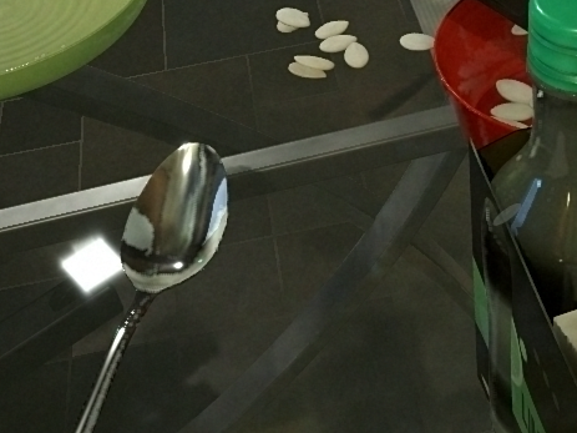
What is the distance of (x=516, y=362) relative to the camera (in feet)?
0.893

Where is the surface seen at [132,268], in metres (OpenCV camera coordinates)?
(-0.062, 0.021, 0.398)

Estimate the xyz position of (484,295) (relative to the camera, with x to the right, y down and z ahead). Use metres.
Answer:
(0.060, 0.024, 0.296)

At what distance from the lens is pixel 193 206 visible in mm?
412

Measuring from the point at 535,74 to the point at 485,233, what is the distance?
55 millimetres

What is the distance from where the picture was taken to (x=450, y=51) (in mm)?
415

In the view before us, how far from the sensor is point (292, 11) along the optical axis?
507 millimetres

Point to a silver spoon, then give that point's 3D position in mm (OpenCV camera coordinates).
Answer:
(180, 217), at (-45, 0, 412)

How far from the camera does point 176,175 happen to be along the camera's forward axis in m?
0.416

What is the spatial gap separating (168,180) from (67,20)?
0.167m

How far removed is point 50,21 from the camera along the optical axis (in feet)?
1.770

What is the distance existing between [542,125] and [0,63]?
0.363 meters

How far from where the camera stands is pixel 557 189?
234 millimetres

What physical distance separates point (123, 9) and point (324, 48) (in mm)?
105

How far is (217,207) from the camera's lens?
405mm
